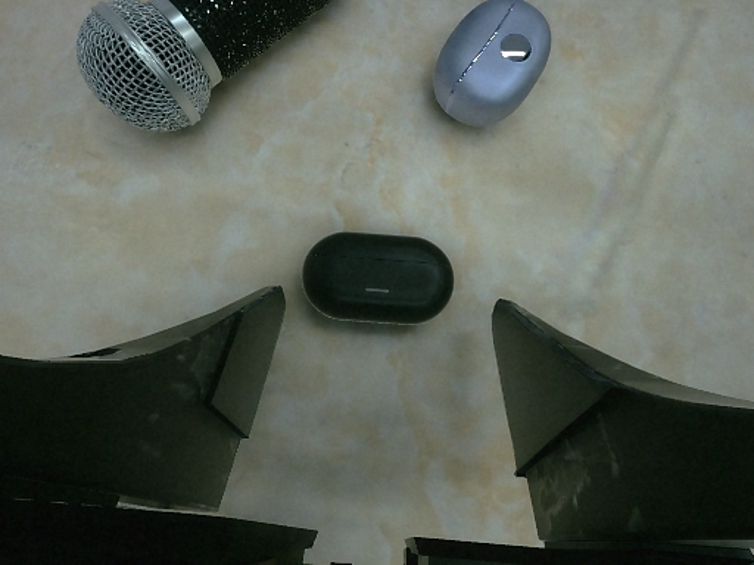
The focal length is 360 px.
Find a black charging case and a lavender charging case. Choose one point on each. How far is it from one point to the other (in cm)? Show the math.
Black charging case: pixel (358, 281), depth ≈ 15.0 cm
Lavender charging case: pixel (485, 66), depth ≈ 16.4 cm
Offset across the image ≈ 11.4 cm
Depth offset = 16.4 - 15.0 = 1.4 cm
Total distance = √(offset across the image² + depth offset²) = √(11.4² + 1.4²) = 11.5 cm
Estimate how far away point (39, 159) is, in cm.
18.2
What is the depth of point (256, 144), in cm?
18.6
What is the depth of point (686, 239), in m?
0.181
